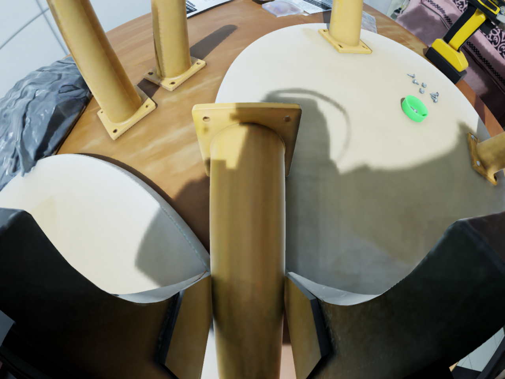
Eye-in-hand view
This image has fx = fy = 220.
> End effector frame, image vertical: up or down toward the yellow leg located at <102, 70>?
Up.
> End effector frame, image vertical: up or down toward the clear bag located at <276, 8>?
Up.
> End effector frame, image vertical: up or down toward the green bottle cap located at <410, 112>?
Up.
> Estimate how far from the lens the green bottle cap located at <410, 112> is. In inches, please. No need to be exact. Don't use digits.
Seven inches.
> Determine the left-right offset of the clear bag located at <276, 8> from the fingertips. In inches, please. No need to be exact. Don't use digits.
Right by two inches.
